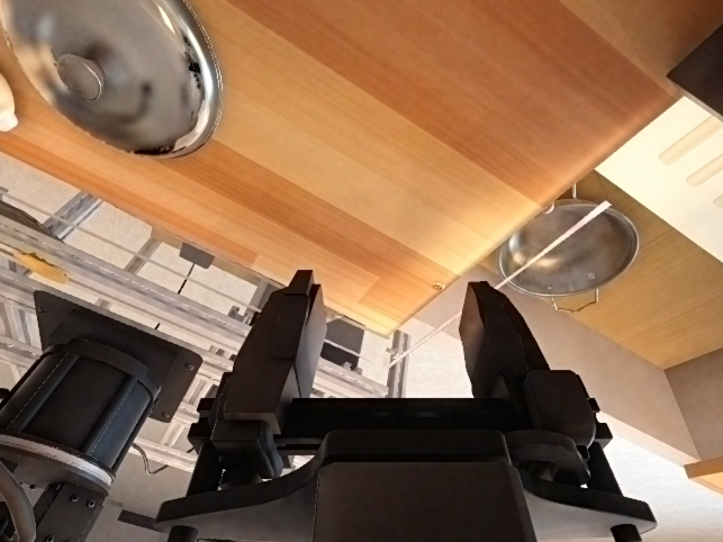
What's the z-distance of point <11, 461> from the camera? around 10.3 inches
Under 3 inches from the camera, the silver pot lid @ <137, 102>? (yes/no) no
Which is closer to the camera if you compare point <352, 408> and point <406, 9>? point <352, 408>
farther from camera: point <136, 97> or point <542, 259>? point <542, 259>
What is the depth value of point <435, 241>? around 8.0 inches
